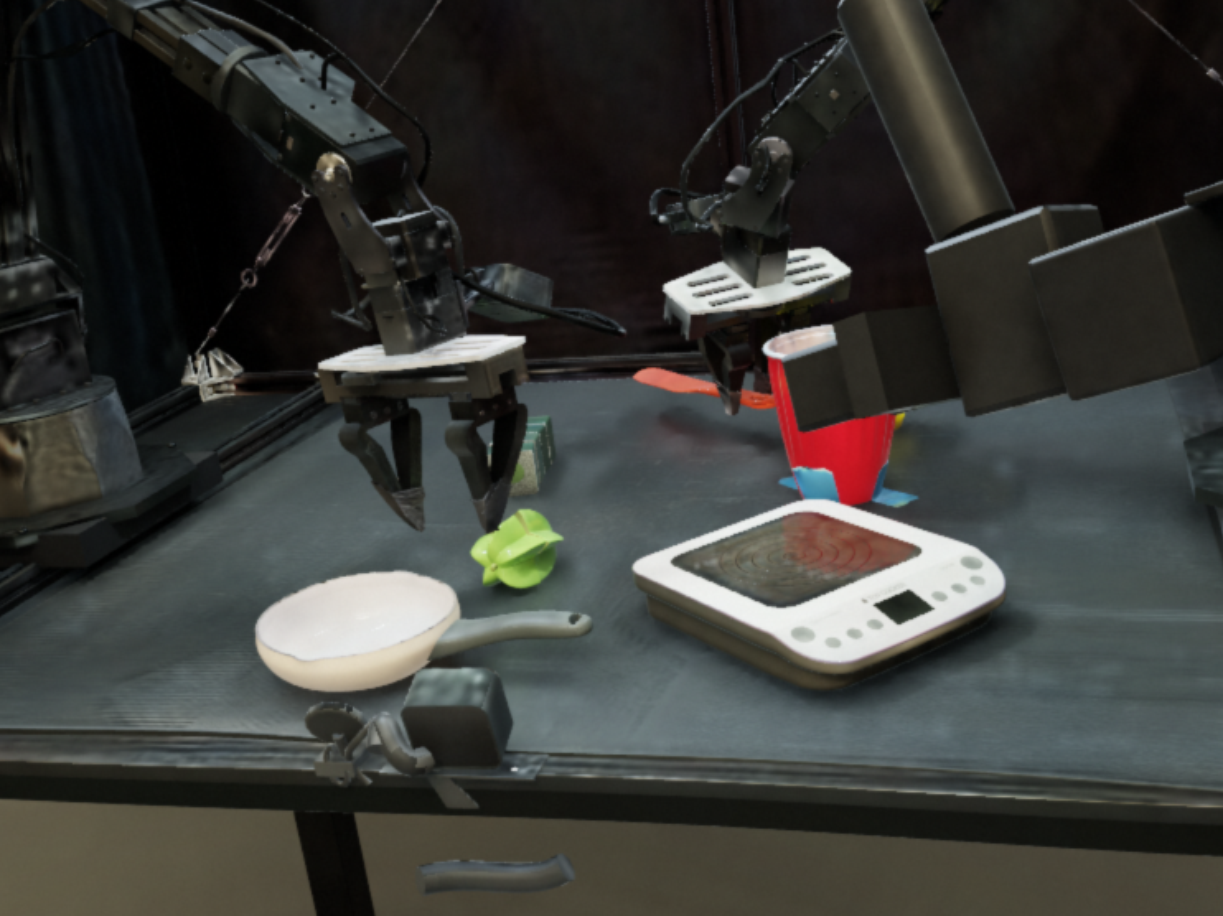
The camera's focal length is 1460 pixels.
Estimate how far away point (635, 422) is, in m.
1.288
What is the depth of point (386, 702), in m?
0.817
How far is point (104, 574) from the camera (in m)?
1.071
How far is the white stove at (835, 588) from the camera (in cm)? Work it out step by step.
Actual size ≈ 16.5 cm
Edge pixels: (697, 639), (962, 543)
Size in the image = √((962 - 697)² + (639 - 543)²) = 282 px
Depth = focal length · actual size / size in the image = 1460 · 16.5 / 282 = 85.4 cm
